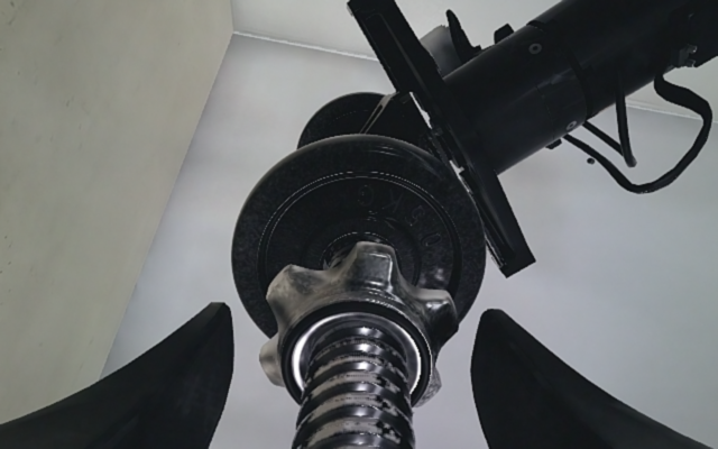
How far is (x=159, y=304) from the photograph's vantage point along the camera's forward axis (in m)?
0.612

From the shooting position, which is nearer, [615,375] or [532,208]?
[615,375]

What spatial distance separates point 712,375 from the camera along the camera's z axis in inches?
26.46

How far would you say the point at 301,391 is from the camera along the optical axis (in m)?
0.115

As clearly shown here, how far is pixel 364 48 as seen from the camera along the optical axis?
0.909 meters

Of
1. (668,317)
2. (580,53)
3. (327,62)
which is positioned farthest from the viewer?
(327,62)

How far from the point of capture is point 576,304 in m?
0.702

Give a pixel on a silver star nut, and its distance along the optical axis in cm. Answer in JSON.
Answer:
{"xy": [318, 295], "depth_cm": 11.0}

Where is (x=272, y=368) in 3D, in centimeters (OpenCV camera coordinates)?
(-2.3, 3.9, 12.1)

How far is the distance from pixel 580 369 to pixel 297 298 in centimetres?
65.9

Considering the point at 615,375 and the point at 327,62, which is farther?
the point at 327,62

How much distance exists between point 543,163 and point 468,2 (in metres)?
0.320

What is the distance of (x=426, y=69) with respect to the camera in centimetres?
20.5

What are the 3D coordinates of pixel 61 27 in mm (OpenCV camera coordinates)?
(-252, -166, 383)

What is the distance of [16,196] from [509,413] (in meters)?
0.408

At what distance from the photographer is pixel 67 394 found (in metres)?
0.487

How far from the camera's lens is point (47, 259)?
414 millimetres

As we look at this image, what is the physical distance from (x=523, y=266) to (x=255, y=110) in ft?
2.182
